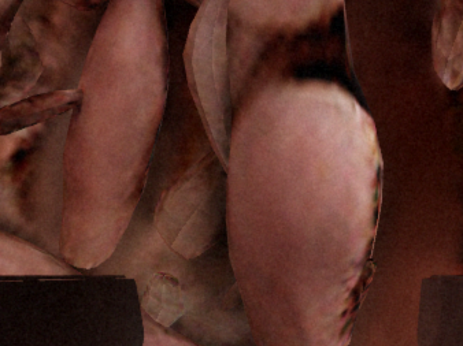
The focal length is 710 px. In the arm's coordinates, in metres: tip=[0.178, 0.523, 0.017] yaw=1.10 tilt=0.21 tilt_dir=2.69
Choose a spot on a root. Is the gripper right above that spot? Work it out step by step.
Root: at (300, 255)
Where the gripper would land: (283, 273)
Error right in the picture ≈ 0.003 m
Error up in the picture ≈ 0.004 m
Picture right, in the arm's axes = (cos(yaw), sin(yaw)) = (cos(1.10), sin(1.10)) = (0.454, 0.891)
Picture up, in the arm's axes = (-sin(yaw), cos(yaw)) = (-0.891, 0.454)
Move = error right × picture right + error up × picture up = 0.003 × (0.454, 0.891) + 0.004 × (-0.891, 0.454) = (-0.002, 0.004) m
Goal = tip + move = (0.178, 0.523) + (-0.002, 0.004) = (0.176, 0.527) m
Length of the move = √((-0.002)² + 0.004²) = 0.004 m
Lined up (within 0.02 m)? 0.004 < 0.02, so yes
